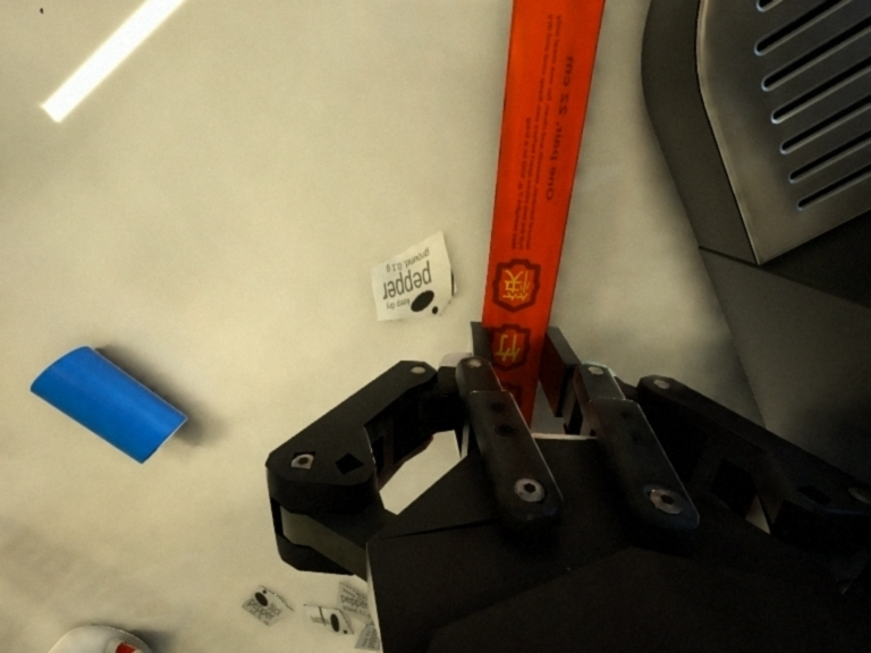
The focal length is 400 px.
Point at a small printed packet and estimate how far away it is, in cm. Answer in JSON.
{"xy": [349, 598], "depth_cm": 27.7}
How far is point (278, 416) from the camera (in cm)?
22.4
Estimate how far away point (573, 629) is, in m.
0.040
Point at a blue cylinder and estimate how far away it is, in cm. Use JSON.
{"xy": [95, 388], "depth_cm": 19.2}
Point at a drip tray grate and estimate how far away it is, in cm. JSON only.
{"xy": [730, 67], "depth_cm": 12.1}
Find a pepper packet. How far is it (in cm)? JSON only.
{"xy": [414, 288], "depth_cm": 19.1}
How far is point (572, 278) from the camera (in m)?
0.189
